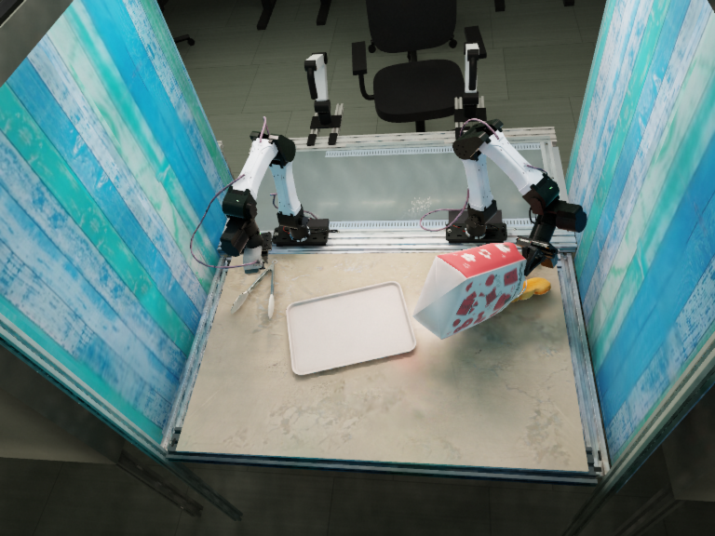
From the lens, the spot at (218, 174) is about six feet away.
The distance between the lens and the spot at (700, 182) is three feet.
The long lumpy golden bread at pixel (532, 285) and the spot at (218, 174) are four feet apart.
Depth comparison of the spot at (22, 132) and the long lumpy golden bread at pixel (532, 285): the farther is the long lumpy golden bread at pixel (532, 285).
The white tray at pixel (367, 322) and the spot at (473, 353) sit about one foot from each other.
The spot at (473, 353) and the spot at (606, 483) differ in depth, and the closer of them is the spot at (606, 483).
